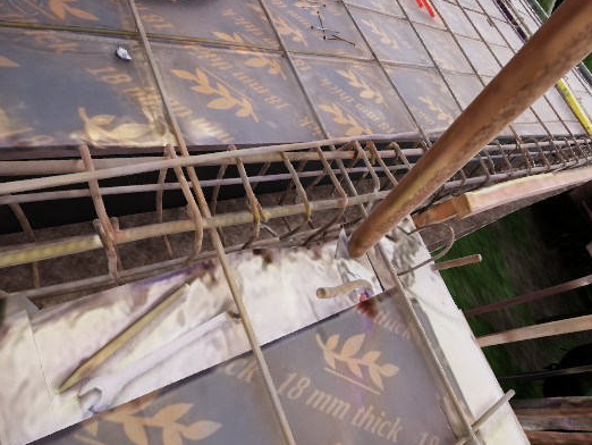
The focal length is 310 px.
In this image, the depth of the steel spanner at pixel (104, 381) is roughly 15.3 in.
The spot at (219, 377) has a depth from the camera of 17.1 in.
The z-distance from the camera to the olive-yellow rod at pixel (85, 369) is 15.0 in.
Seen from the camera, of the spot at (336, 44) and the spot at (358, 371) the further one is the spot at (336, 44).
